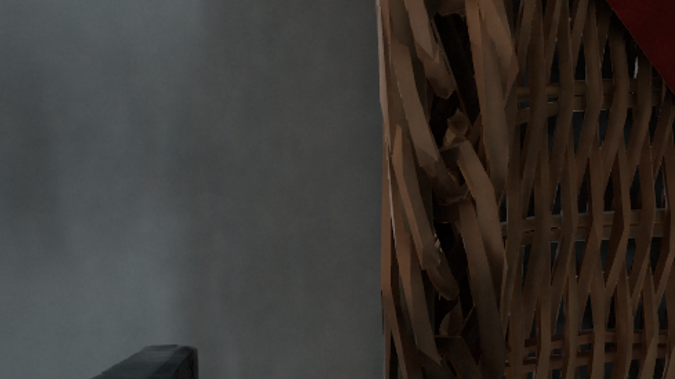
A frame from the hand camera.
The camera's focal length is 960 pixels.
<question>What's the distance between pixel [476, 195] and the brown wicker basket near [431, 3]?
a. 2.4 centimeters
b. 4.3 centimeters
c. 7.7 centimeters</question>
<answer>a</answer>
<question>Pixel [8, 335] from pixel [539, 68], distance?
a. 15.5 centimeters
b. 10.0 centimeters
c. 24.0 centimeters</question>
<answer>b</answer>
<question>How far would I have to move to get from pixel [525, 292] to pixel [367, 160] in a straight line?
a. 3.8 centimeters
b. 6.0 centimeters</question>
<answer>a</answer>
<question>Report the depth value at pixel [282, 287].
a. 26.7 centimeters
b. 62.4 centimeters
c. 40.8 centimeters
d. 17.4 centimeters</question>
<answer>d</answer>
<question>Please give distance of pixel [345, 48] from pixel [282, 287].
a. 9.4 centimeters
b. 19.9 centimeters
c. 4.5 centimeters
d. 2.1 centimeters</question>
<answer>c</answer>
<question>Give the range difference of pixel [525, 292] relative to the brown wicker basket near [431, 3].
a. 6.0 centimeters
b. 3.4 centimeters</question>
<answer>a</answer>
<question>Tell me the distance from the camera to pixel [476, 195].
a. 11.1 centimeters
b. 7.1 centimeters</question>
<answer>a</answer>
<question>What's the camera's distance to pixel [345, 48]?
a. 3.9 centimeters
b. 1.8 centimeters
c. 8.2 centimeters
d. 17.3 centimeters</question>
<answer>d</answer>
